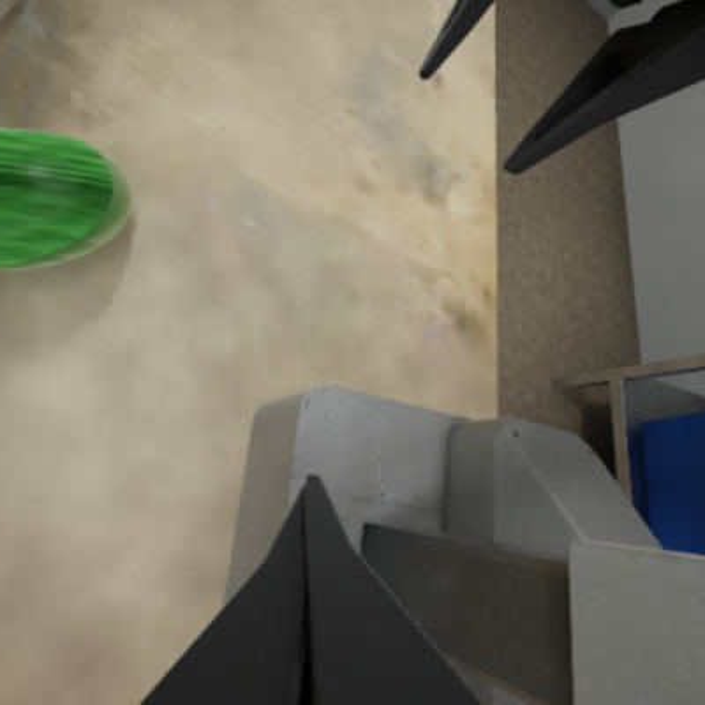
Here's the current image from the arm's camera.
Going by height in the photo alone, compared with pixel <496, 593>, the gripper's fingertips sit higher.
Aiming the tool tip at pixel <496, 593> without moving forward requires 0.18 metres to the right and 0.34 metres down.
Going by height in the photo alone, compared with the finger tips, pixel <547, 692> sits lower.
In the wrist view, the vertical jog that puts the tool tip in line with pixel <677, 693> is 0.25 metres down.
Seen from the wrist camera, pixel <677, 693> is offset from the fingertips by 0.24 metres to the right.
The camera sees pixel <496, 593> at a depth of 0.46 metres.
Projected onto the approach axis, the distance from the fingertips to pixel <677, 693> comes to 0.09 metres.
